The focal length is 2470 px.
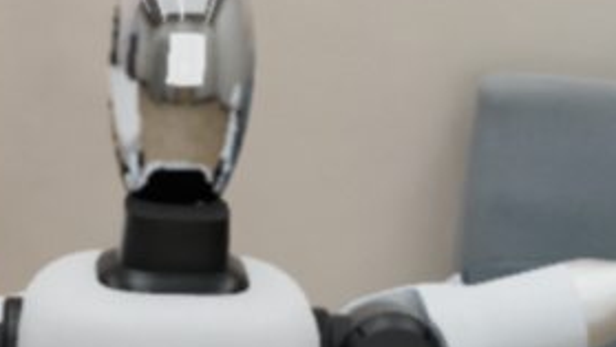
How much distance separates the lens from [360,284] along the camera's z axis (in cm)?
421.4

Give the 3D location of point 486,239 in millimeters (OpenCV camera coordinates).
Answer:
(291, 108, 4018)

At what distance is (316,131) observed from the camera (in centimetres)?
412.7

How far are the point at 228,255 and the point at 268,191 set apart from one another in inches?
75.03

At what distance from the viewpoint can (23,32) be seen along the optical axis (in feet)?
13.203

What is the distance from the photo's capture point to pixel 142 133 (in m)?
2.210

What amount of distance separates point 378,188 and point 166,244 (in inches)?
77.58

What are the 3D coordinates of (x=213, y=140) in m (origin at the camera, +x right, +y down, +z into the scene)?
(-0.085, -0.030, 2.214)

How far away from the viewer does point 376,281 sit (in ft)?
13.833

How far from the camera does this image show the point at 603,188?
13.229ft

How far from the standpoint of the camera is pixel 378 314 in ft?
7.513

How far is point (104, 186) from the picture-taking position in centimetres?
411.5

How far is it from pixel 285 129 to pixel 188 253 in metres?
1.908

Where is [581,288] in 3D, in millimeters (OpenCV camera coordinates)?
(258, 108, 2318)

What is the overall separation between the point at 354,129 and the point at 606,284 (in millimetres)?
1834

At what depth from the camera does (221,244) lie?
2226 mm
